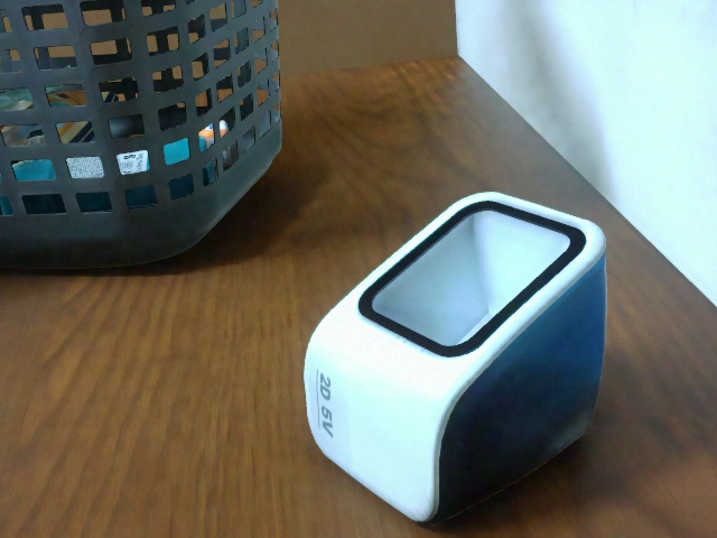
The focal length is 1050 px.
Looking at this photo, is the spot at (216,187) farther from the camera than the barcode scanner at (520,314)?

yes

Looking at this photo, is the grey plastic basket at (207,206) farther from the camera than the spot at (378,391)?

yes

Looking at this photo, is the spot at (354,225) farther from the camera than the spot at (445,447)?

yes

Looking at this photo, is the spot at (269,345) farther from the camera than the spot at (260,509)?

yes

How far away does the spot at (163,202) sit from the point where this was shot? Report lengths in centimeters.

around 63.7cm

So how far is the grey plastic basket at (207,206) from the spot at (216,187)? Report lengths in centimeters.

around 1.5cm

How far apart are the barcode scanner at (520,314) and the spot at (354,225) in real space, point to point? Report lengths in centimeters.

around 31.6cm

